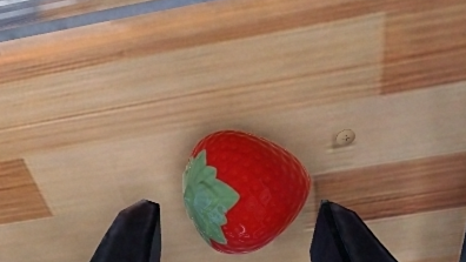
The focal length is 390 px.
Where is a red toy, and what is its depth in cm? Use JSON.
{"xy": [251, 208], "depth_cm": 11.2}
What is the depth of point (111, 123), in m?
0.142
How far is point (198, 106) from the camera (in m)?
0.139
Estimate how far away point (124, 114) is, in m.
0.141
